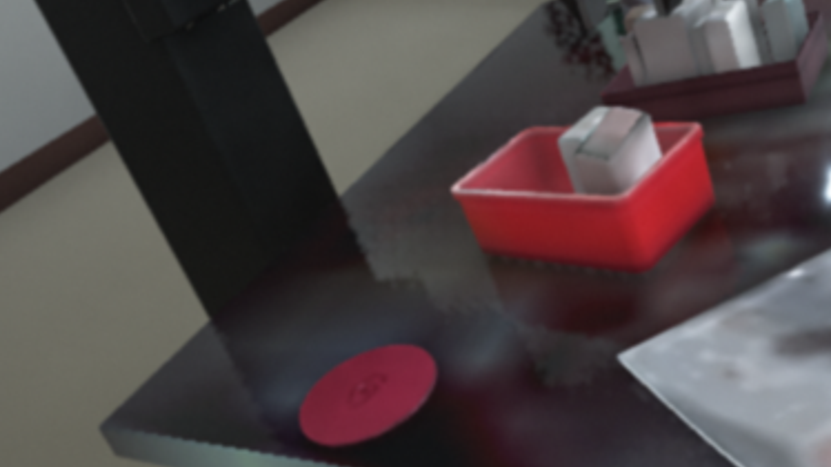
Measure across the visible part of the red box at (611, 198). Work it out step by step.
Real span ≈ 16.2 cm
Edge pixels: (460, 204), (712, 195)
Span in pixels = √((712 − 460)² + (204 − 195)²) = 252 px
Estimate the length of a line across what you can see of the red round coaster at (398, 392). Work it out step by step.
Real span ≈ 8.9 cm
Edge pixels: (302, 428), (435, 362)
Span in pixels = √((435 − 302)² + (428 − 362)²) = 148 px
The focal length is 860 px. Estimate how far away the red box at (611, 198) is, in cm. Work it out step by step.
Distance from the camera = focal length × real span / span in pixels = 860 × 16.2 / 252 = 55.3 cm
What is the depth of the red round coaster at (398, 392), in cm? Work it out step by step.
Distance from the camera = focal length × real span / span in pixels = 860 × 8.9 / 148 = 51.7 cm
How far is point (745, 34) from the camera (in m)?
0.649
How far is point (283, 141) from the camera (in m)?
1.008
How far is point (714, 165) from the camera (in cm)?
60.1
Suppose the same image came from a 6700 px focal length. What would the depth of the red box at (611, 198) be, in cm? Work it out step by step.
Distance from the camera = focal length × real span / span in pixels = 6700 × 16.2 / 252 = 430.7 cm
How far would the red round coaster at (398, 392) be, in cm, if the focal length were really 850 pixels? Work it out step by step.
Distance from the camera = focal length × real span / span in pixels = 850 × 8.9 / 148 = 51.1 cm
